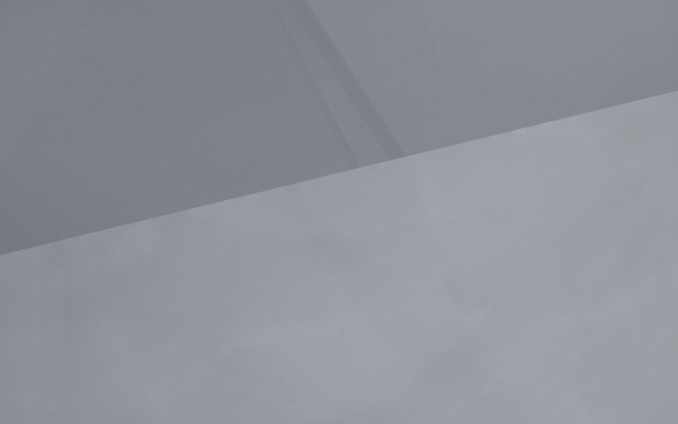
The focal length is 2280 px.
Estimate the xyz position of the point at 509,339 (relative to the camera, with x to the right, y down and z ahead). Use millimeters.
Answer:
(20, 15, 268)

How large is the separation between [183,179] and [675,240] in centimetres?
6.4

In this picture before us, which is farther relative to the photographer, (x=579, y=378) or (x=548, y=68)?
(x=548, y=68)

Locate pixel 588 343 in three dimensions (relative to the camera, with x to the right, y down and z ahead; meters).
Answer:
(0.029, 0.015, 0.265)

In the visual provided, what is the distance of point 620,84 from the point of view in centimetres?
29.0

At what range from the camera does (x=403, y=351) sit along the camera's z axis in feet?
0.888

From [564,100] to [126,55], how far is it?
56mm

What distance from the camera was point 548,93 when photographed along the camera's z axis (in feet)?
0.951

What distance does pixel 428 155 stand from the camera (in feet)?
0.965

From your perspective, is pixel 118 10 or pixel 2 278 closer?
pixel 118 10

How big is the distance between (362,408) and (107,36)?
0.055 m

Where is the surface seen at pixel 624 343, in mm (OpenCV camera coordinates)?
(33, 15, 263)

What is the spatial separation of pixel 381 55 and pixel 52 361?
5.6 centimetres

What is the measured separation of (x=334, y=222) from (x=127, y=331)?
2.9 cm

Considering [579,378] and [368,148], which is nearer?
[579,378]

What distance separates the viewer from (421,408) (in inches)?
10.38

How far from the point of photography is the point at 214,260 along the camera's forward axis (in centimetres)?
29.0

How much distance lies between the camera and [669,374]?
0.258 metres

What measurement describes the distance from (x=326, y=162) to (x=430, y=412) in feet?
0.147

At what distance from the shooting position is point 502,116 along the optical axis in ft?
0.958

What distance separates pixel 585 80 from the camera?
0.289 metres
